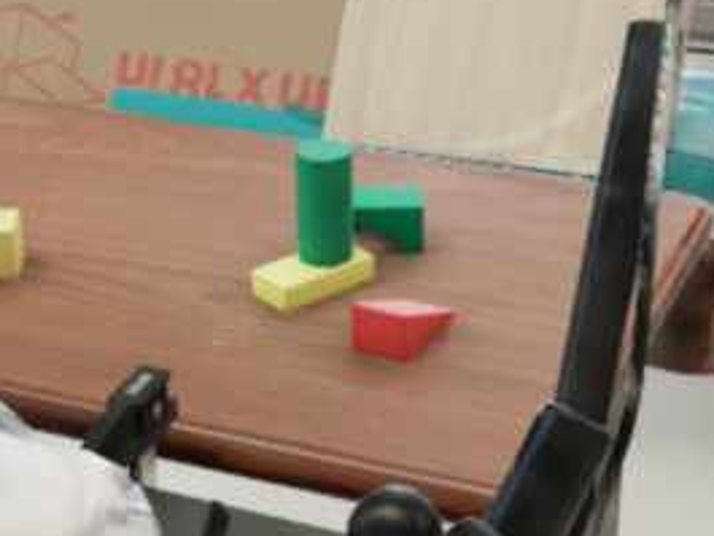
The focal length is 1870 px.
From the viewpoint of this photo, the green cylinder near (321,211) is 96.5cm away.
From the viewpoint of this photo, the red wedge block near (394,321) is 90.9cm away.
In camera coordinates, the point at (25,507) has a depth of 54.6cm.
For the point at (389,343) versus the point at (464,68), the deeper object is the point at (464,68).
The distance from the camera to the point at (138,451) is 82.4cm.
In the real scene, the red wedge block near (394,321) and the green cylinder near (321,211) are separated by 8.7cm, point to point.
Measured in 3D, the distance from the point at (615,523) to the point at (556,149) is 23.4cm.
